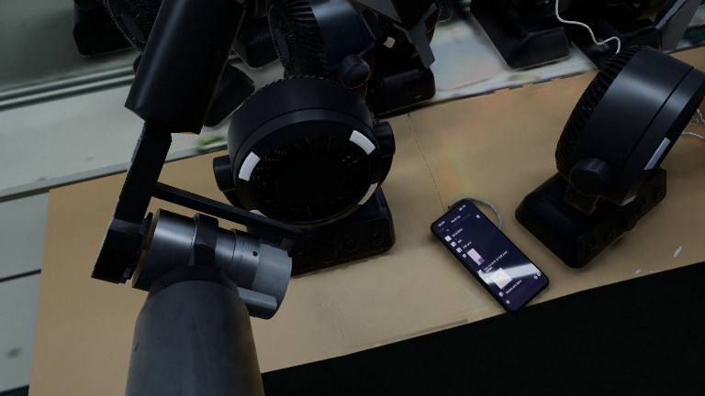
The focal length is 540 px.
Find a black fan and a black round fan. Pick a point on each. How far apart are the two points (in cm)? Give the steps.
Black fan: at (274, 127), depth ≈ 56.0 cm
Black round fan: at (614, 197), depth ≈ 62.5 cm
Difference in the image plane ≈ 39.3 cm
Depth difference = 62.5 − 56.0 = 6.5 cm
Distance = √(difference in the image plane² + depth difference²) = √(39.3² + 6.5²) = 39.8 cm
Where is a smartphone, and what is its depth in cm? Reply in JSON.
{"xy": [499, 269], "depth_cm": 72.5}
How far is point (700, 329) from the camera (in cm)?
144.5
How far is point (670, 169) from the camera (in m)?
0.825
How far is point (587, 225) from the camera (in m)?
0.699
